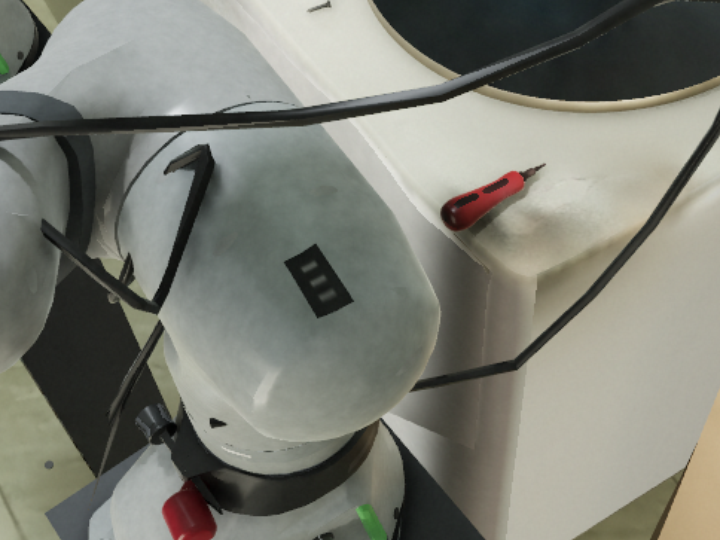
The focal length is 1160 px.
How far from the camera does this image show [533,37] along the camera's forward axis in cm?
104.6

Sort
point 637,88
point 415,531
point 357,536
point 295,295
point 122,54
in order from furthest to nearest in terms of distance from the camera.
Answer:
point 637,88, point 415,531, point 357,536, point 122,54, point 295,295

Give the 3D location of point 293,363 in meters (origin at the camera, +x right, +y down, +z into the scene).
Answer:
(-0.026, 0.036, 0.445)

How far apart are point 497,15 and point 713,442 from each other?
46.5 centimetres

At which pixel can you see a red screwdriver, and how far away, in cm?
(467, 206), 93.4 cm

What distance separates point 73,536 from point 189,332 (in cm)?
39.9

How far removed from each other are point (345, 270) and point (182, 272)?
0.07m

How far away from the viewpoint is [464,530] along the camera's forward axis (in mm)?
797

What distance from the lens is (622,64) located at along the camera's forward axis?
40.19 inches

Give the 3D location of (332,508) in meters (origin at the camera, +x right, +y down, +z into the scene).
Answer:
(-0.017, 0.145, 0.706)

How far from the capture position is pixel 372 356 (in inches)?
17.86

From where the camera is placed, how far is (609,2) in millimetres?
1063

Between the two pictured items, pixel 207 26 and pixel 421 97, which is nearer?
pixel 421 97

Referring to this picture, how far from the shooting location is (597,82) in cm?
101.2

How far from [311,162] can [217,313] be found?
0.07 meters

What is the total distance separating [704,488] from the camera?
122.2cm

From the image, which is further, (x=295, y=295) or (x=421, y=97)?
(x=295, y=295)

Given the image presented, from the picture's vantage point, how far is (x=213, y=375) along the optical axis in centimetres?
47.5
